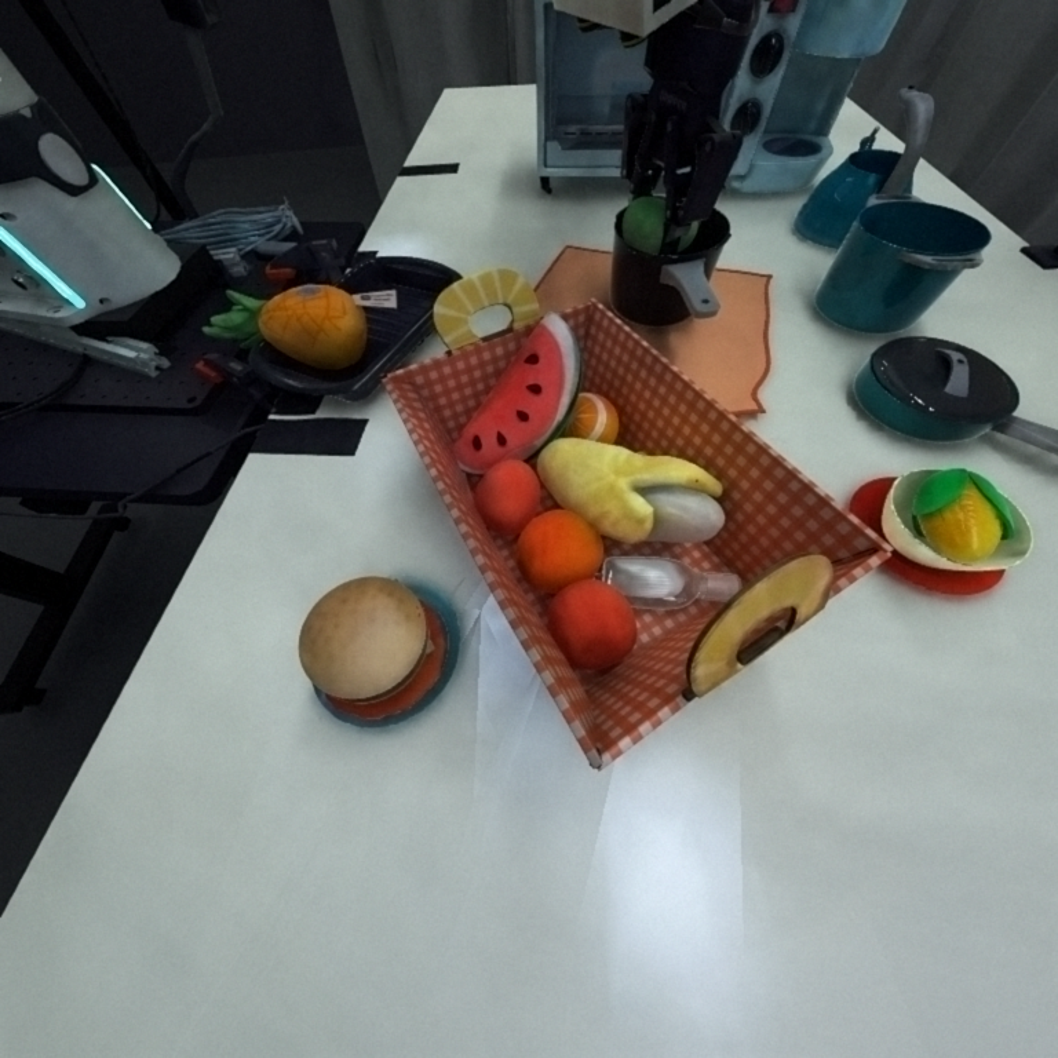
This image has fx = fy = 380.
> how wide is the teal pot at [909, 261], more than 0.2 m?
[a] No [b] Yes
a
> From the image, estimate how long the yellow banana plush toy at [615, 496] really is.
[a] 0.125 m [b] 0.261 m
a
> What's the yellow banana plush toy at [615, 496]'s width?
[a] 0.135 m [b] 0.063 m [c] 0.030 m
b
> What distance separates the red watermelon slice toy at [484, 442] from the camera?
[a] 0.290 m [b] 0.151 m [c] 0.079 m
a
